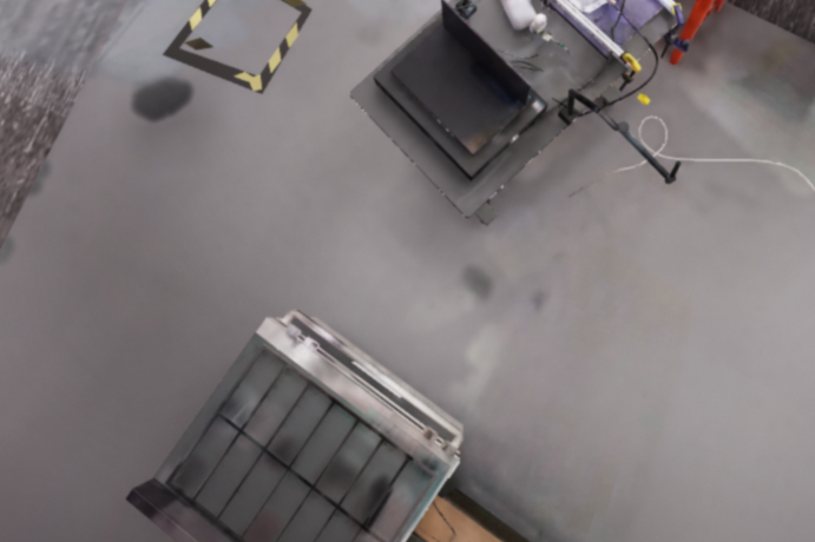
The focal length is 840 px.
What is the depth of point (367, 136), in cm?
374.0
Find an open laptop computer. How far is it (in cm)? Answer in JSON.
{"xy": [481, 99], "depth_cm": 277.8}
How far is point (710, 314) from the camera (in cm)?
347.4
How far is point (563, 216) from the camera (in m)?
3.599
